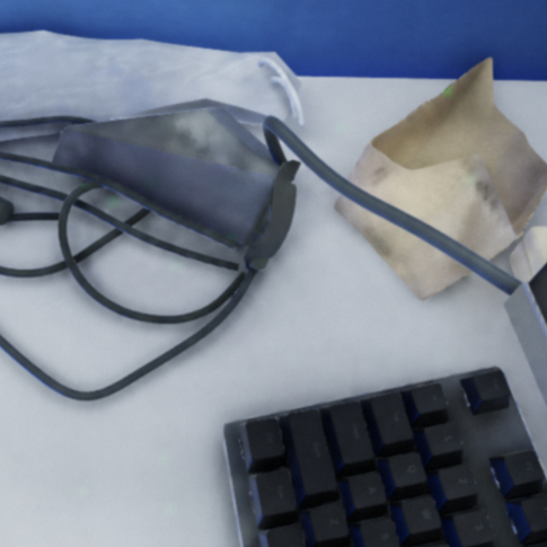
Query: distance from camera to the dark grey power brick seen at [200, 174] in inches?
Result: 14.2 inches
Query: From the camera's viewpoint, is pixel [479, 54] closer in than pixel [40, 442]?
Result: no
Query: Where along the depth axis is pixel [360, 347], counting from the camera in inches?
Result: 14.5 inches
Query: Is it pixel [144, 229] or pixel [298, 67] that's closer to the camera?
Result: pixel [144, 229]
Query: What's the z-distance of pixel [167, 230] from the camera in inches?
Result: 15.5 inches
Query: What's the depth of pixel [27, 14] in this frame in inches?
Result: 16.0 inches
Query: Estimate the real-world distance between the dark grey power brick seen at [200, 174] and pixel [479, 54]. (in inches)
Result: 8.9 inches
